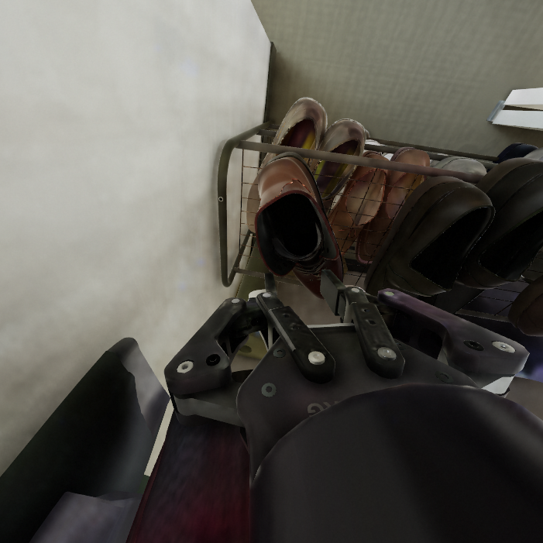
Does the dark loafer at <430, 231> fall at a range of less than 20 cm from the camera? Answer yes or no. no
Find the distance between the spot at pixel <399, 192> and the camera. about 51.0 cm
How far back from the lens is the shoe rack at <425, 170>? about 32.0 cm
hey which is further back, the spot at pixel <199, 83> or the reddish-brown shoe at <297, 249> the reddish-brown shoe at <297, 249>
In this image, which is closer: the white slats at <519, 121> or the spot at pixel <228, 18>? the spot at pixel <228, 18>
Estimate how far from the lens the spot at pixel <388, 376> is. about 7.1 cm
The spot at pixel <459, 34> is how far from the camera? about 56.1 cm
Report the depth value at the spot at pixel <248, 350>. about 58.7 cm
